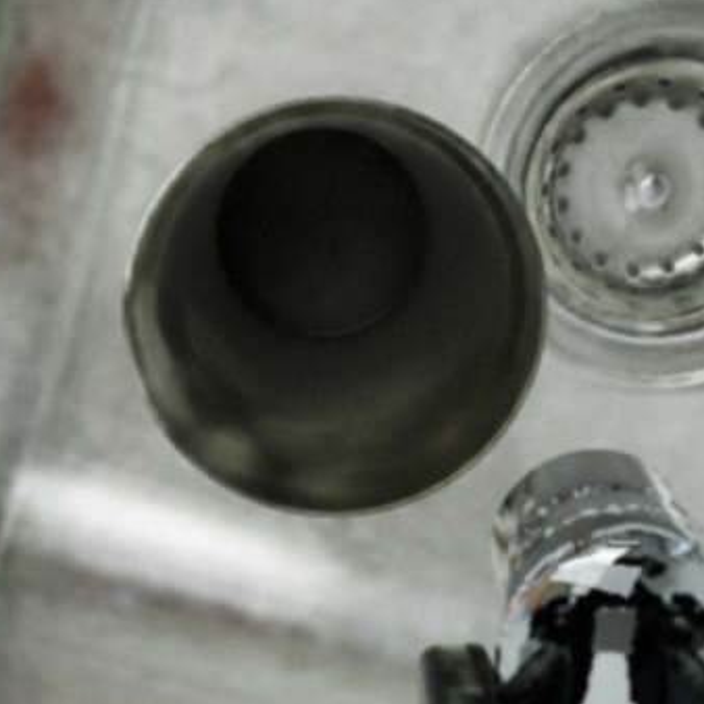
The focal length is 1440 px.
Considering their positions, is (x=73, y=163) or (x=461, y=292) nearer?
(x=461, y=292)

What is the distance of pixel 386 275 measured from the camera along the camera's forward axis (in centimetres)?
42.7

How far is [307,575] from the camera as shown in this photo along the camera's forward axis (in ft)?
1.47

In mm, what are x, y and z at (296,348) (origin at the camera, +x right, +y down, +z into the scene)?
(-16, -1, 413)

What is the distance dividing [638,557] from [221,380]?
0.22m

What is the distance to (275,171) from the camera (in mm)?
419

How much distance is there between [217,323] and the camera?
1.256ft

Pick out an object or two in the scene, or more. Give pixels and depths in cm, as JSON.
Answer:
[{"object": "tumbler", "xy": [321, 244], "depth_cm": 42.4}, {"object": "sink drain strainer", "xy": [675, 146], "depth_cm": 45.8}]

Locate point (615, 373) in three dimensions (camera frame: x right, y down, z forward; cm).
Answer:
(8.1, 0.7, 44.5)

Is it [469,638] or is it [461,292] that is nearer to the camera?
[461,292]

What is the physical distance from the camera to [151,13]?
41.8cm

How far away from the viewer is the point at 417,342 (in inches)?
15.15

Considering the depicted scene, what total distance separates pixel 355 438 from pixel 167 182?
0.09m

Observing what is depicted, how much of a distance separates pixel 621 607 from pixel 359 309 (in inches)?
11.56

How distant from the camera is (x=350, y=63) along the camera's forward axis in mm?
422

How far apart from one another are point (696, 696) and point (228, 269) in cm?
29.7

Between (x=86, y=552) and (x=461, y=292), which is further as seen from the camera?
(x=86, y=552)

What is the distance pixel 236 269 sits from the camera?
425mm
